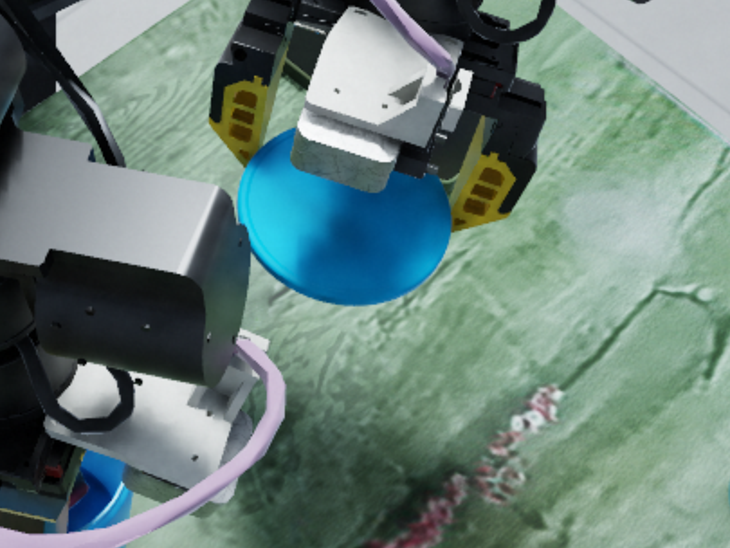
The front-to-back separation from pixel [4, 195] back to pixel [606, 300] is 0.432 m.
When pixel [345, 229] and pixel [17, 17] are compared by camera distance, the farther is pixel [345, 229].
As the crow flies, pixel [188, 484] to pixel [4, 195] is 0.145 m.
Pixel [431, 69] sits 0.522 m from the camera.
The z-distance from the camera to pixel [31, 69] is 0.948 m.
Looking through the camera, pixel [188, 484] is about 0.511 m away.
